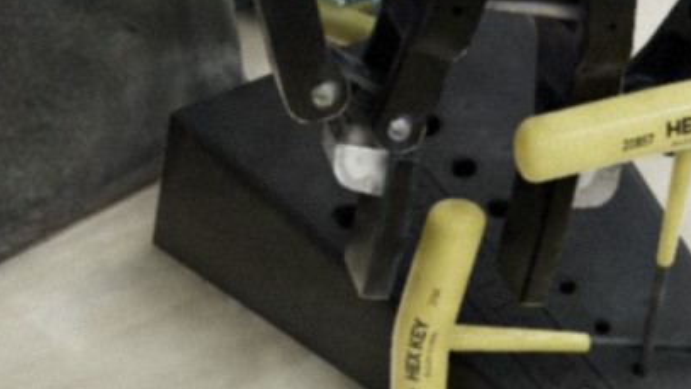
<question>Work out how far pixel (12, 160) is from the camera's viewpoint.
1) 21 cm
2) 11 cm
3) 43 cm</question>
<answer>3</answer>
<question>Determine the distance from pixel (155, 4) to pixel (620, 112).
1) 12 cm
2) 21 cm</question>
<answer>2</answer>
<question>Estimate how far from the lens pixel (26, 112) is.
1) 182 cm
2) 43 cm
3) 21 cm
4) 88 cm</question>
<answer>2</answer>
